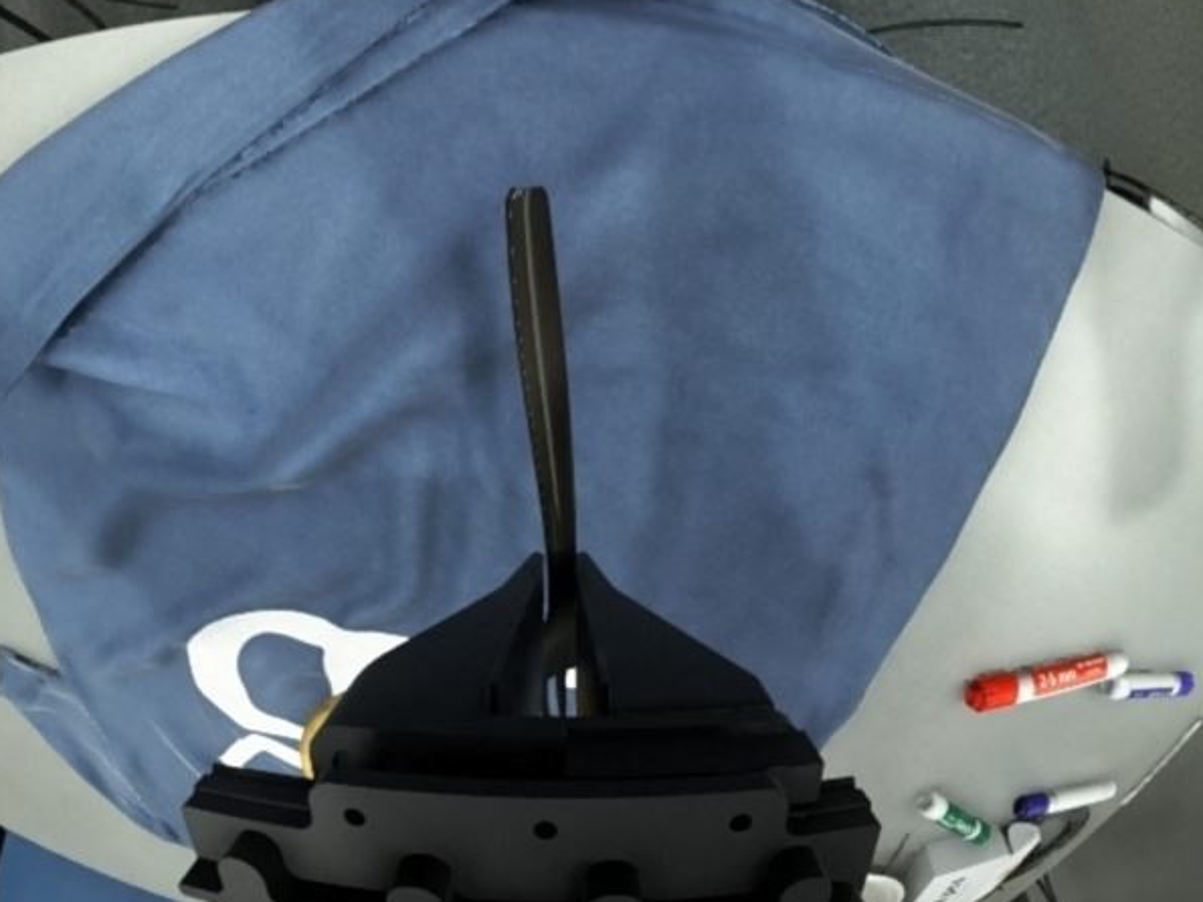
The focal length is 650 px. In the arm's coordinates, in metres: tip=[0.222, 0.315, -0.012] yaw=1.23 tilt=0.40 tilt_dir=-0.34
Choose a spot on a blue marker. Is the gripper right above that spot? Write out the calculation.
Blue marker: at (1135, 684)
Going straight down, the gripper lands at: (566, 435)
Gap right in the image ≈ 0.362 m
Gap up in the image ≈ -0.165 m
Image right, in the arm's axes = (cos(yaw), sin(yaw)) = (cos(1.23), sin(1.23)) = (0.334, 0.942)
Image up, in the arm's axes = (-sin(yaw), cos(yaw)) = (-0.942, 0.334)
Move = gap right × image right + gap up × image up = 0.362 × (0.334, 0.942) + (-0.165) × (-0.942, 0.334) = (0.276, 0.286) m
Target = tip + move = (0.222, 0.315) + (0.276, 0.286) = (0.498, 0.601) m
Length of the move = √(0.276² + 0.286²) = 0.397 m
Lined up (within 0.02 m)? 0.397 ≥ 0.02, so no
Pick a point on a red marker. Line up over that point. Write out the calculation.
Red marker: at (1094, 672)
Going straight down, the gripper lands at: (566, 435)
Gap right in the image ≈ 0.302 m
Gap up in the image ≈ -0.140 m
Image right, in the arm's axes = (cos(yaw), sin(yaw)) = (cos(1.23), sin(1.23)) = (0.334, 0.942)
Image up, in the arm's axes = (-sin(yaw), cos(yaw)) = (-0.942, 0.334)
Move = gap right × image right + gap up × image up = 0.302 × (0.334, 0.942) + (-0.140) × (-0.942, 0.334) = (0.233, 0.238) m
Target = tip + move = (0.222, 0.315) + (0.233, 0.238) = (0.455, 0.553) m
Length of the move = √(0.233² + 0.238²) = 0.333 m
Already lined up (within 0.02 m)? 0.333 ≥ 0.02, so no
